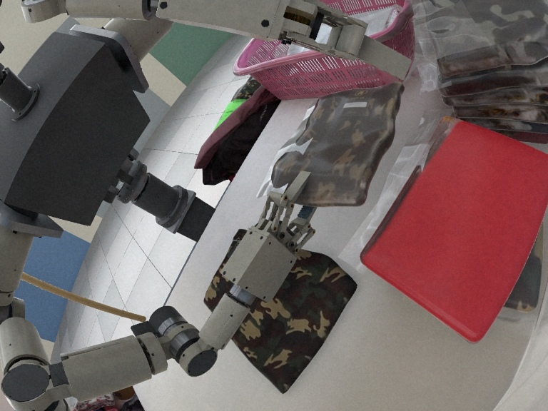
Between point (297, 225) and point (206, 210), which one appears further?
point (206, 210)

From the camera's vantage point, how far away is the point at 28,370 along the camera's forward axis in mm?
177

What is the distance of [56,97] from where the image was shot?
0.869 feet

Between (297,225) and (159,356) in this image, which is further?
(297,225)

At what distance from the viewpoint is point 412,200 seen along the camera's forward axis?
299 mm

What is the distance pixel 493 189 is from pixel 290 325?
353 mm

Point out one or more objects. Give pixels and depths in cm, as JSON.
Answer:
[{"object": "red slab", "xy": [464, 270], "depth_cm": 22.6}, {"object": "maroon garment", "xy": [260, 95], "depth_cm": 77.9}, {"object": "dark camouflage packet", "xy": [341, 161], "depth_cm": 36.0}]

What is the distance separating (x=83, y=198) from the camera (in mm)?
424

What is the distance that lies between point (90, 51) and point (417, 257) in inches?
21.37

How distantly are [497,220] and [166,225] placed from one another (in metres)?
0.754

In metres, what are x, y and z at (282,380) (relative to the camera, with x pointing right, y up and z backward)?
(0.013, -0.278, -0.350)

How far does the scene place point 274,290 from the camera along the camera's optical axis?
370 millimetres

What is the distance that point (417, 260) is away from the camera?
0.875ft

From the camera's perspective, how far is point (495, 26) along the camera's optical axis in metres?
0.186

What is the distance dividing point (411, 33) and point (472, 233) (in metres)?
0.494

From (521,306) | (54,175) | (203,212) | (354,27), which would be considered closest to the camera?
(354,27)

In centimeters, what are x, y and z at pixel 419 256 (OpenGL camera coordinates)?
(16.9, -5.9, -26.6)

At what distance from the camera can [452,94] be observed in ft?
0.953
